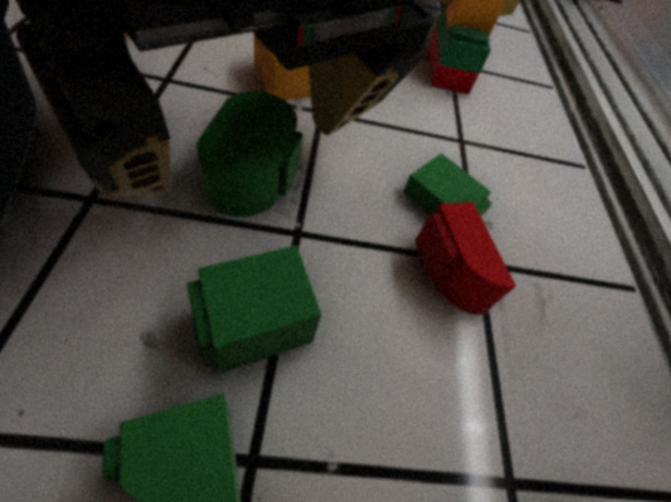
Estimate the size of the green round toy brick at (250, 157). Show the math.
True size ≈ 6.8 cm
Edge pixels: (250, 91), (250, 216)
Apparent size = 216 - 91 = 125 px
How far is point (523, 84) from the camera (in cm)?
34.3
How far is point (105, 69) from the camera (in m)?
0.113
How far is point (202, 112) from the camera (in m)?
0.239
